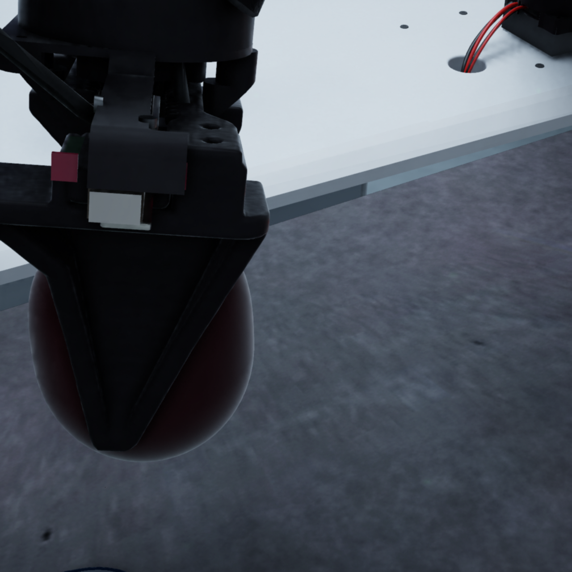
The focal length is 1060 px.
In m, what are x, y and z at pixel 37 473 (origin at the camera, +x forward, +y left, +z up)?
(0.416, 0.097, -0.073)

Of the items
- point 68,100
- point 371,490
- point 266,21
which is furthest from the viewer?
point 266,21

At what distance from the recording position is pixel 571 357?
1.560 feet

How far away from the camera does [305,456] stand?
1.396 feet

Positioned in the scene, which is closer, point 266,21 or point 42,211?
point 42,211

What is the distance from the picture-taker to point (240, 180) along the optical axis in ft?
0.687

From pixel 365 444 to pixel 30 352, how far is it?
156 millimetres

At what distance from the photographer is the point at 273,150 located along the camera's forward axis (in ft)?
1.993

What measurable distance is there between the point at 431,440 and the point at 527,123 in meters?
0.281

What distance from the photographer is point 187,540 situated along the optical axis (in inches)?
15.37

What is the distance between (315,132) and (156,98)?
0.339 m

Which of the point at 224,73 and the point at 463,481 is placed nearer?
the point at 224,73

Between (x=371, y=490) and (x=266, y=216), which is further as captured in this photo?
(x=371, y=490)

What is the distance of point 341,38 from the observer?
724 millimetres

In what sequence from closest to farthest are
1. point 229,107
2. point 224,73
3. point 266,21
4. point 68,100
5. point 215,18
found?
point 68,100
point 215,18
point 224,73
point 229,107
point 266,21

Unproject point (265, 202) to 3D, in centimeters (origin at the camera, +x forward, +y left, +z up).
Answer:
(22.5, 0.4, 1.8)

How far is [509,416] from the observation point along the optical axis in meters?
0.445

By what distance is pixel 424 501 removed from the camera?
407mm

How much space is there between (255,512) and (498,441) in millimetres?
105

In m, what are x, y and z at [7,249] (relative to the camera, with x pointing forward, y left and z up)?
(0.532, 0.139, 0.018)

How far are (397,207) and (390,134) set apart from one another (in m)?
0.067

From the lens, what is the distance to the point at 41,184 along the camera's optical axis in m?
0.220

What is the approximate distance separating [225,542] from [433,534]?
0.077 meters
